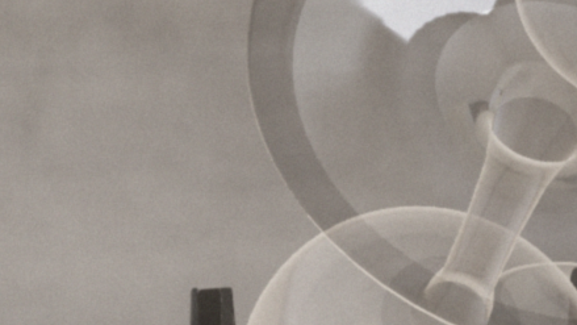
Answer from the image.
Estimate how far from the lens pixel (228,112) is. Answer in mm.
~252 mm
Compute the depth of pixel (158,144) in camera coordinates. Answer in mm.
~253 mm
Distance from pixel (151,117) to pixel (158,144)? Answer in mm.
~7 mm
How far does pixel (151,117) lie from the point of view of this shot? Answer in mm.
~250 mm
